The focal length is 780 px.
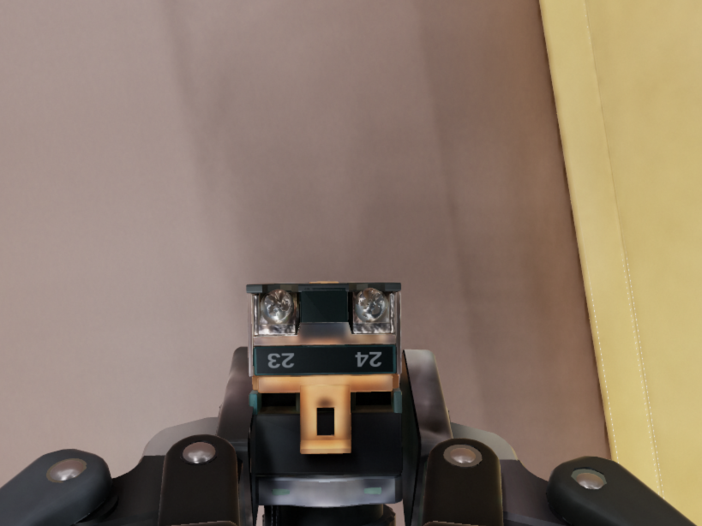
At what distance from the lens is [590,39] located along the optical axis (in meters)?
0.261

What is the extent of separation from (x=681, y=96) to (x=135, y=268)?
212mm

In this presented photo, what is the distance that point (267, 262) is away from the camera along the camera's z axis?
11.48 inches

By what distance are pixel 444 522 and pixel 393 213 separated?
0.639 feet

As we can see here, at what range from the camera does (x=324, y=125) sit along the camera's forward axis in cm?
29.2

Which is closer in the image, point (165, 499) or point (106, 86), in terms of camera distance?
point (165, 499)

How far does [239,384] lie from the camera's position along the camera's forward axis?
0.490ft

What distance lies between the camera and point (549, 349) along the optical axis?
293 mm

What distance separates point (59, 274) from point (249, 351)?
17.4cm

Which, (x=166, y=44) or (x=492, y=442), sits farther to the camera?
(x=166, y=44)

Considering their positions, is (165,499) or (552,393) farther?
(552,393)

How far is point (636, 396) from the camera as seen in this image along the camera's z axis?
260 mm

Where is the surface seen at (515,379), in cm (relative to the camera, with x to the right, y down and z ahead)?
(6.2, 4.4, 29.2)

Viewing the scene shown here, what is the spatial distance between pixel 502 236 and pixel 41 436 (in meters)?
0.191

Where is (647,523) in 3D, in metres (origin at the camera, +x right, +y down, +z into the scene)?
(0.043, 0.038, 0.110)

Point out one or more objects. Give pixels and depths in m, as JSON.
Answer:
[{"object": "red button", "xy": [338, 404], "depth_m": 0.141}]

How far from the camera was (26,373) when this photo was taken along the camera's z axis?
0.290 meters

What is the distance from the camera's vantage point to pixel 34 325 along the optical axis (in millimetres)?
290
